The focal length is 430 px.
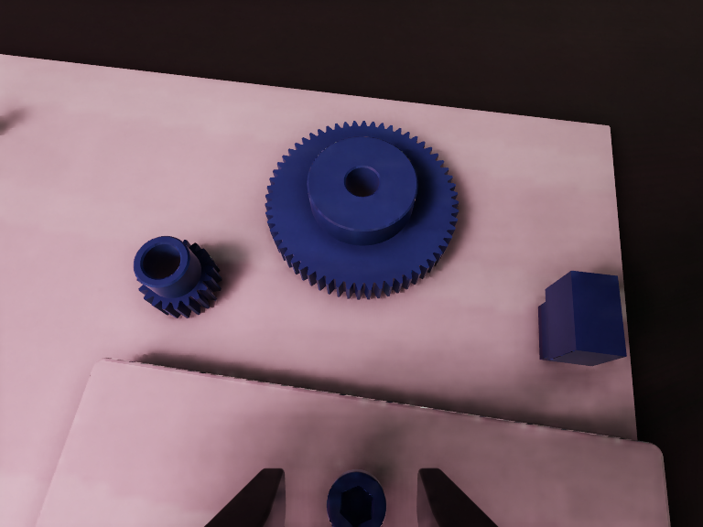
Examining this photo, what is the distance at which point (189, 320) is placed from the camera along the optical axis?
0.135m

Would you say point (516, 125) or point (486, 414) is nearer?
point (486, 414)

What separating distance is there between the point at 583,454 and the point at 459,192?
87 mm

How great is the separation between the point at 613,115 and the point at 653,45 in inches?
1.79

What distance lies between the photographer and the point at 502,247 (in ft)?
0.471

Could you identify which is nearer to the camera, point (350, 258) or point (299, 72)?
point (350, 258)

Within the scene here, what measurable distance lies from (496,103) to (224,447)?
15.7 centimetres

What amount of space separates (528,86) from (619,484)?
14.6 cm

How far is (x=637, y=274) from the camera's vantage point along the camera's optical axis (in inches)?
5.78

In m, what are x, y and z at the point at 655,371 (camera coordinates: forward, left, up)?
(0.135, -0.095, -0.034)

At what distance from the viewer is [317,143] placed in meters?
0.147

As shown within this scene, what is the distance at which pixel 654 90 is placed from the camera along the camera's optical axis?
176mm

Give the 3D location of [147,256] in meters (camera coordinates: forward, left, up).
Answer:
(0.122, 0.058, 0.002)

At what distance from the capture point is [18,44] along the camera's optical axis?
7.32 inches

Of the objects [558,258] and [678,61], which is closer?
[558,258]

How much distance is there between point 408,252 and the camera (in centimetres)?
13.2

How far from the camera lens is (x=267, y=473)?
80 mm
